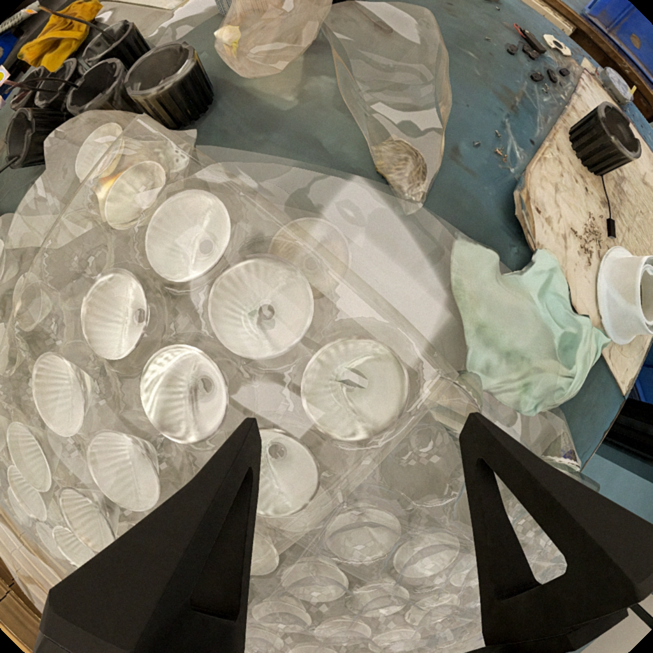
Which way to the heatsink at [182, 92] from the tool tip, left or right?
left
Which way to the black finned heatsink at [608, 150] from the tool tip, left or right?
right
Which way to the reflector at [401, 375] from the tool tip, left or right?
right
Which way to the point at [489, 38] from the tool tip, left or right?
right
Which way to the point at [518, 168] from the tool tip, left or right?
right
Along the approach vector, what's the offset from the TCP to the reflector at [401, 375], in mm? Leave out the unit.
42
